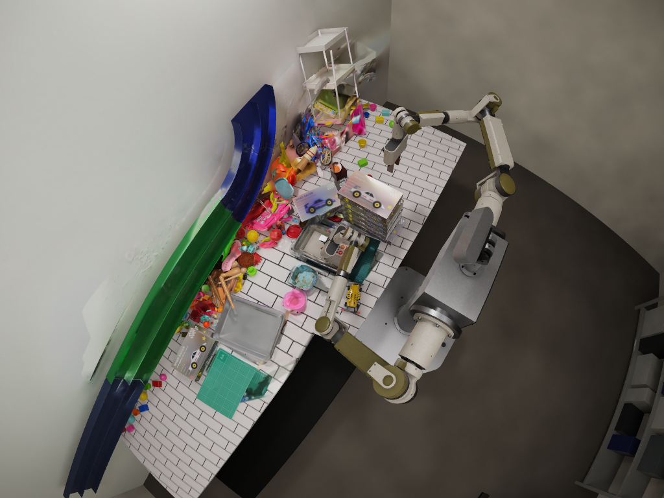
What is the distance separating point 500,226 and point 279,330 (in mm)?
2025

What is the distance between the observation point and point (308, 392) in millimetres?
1478

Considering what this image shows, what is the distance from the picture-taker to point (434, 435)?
1.64 meters

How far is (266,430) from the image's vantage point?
1401mm

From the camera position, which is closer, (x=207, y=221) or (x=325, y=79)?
(x=207, y=221)

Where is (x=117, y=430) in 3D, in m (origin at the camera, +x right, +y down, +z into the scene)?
(-1.153, 0.972, 1.010)

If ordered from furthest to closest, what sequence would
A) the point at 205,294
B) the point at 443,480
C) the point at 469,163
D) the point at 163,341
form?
the point at 469,163 > the point at 443,480 > the point at 205,294 > the point at 163,341

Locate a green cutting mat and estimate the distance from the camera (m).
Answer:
(218, 392), 1.202 m

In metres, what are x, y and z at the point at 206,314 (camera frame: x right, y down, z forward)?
(-0.638, 0.331, 1.338)

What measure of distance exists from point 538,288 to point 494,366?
0.77 metres

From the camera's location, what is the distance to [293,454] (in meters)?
1.66

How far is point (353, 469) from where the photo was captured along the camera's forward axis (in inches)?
62.60

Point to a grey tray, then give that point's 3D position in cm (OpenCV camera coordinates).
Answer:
(262,324), at (-33.6, 36.4, 132.3)

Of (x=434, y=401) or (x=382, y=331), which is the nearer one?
(x=382, y=331)

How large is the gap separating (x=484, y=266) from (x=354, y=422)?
1.56m

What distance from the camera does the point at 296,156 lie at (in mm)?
1631

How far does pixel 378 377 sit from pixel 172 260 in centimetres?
90.4

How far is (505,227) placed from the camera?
7.186ft

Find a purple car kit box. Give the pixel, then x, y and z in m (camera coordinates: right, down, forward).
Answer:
[327, 200], at (-0.024, -0.239, 1.408)

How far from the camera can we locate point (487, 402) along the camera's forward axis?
65.99 inches
